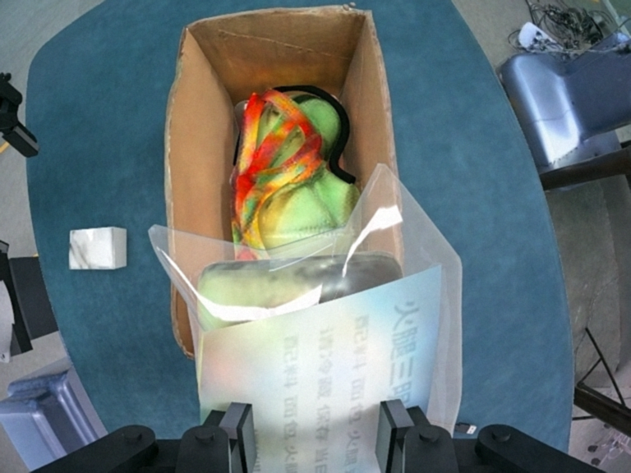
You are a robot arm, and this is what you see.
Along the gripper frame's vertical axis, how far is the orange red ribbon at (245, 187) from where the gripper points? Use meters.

The TCP, moving up or down in the gripper's frame to center on the orange red ribbon at (245, 187), needs to go 0.104 m up.

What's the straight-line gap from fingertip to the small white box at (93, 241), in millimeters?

The small white box at (93, 241) is 335 mm away.

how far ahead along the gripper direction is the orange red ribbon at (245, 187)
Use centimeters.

Roughly 14.4 cm.

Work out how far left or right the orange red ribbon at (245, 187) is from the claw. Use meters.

Close to 0.058 m left.

